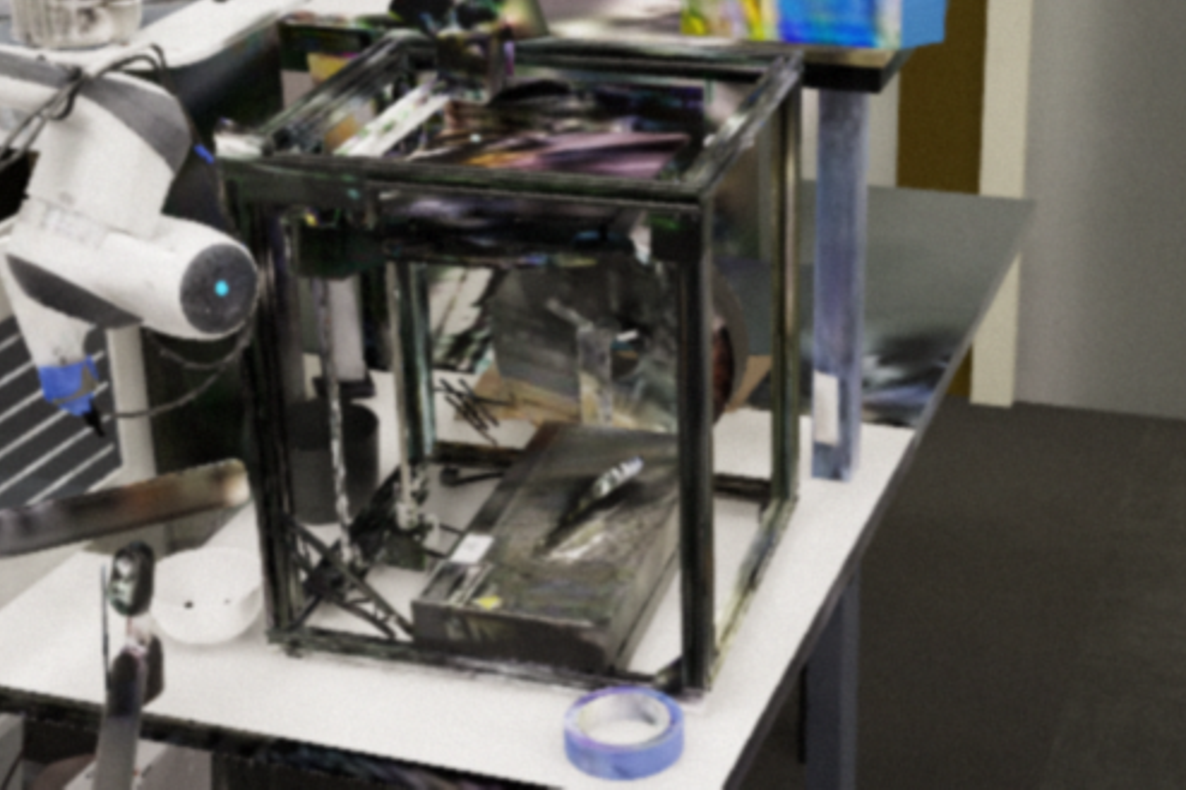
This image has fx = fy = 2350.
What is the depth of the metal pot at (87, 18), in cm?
209.5
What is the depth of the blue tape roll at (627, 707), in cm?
193.9
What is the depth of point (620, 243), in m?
1.98
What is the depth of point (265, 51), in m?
2.31
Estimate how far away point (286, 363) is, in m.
2.44
